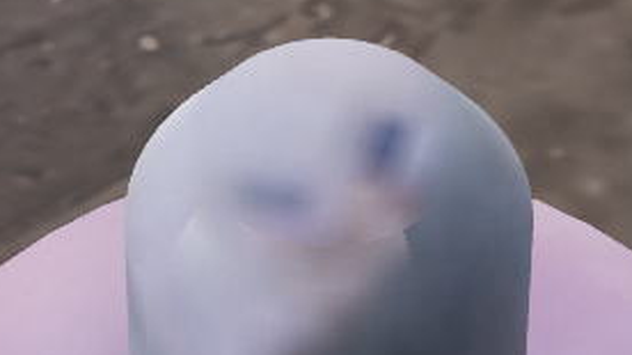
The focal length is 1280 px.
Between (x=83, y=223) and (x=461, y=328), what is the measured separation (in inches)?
1.13

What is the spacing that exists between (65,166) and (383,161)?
0.326m

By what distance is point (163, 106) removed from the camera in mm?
354

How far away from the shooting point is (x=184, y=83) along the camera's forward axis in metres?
0.359

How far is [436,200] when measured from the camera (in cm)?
2.3

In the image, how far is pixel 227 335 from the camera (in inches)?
0.90

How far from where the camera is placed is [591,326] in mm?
46

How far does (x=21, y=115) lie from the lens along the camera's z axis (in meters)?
0.354

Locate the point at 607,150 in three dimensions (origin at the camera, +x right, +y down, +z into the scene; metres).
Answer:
(0.076, -0.007, 0.338)

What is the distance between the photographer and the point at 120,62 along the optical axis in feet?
1.197

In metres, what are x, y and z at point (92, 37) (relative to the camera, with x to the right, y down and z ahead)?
(-0.065, -0.041, 0.372)

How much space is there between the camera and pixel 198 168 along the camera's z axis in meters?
0.023

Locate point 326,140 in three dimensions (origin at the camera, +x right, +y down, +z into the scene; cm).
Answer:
(0.0, -0.1, 2.4)

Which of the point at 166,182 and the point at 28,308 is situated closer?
the point at 166,182

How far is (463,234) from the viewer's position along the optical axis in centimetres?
2.3
